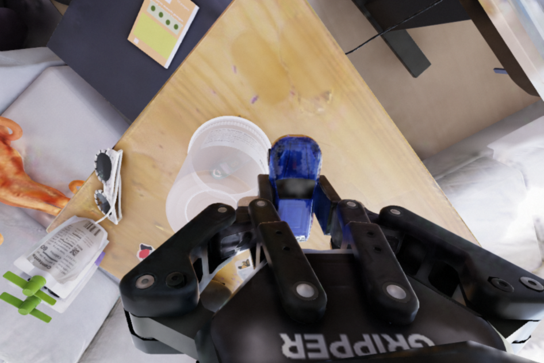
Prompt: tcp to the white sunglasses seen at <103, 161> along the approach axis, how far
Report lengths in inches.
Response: roughly 7.1 in

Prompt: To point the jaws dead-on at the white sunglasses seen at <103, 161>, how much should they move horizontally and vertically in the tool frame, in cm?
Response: left by 22.4 cm / down by 4.6 cm

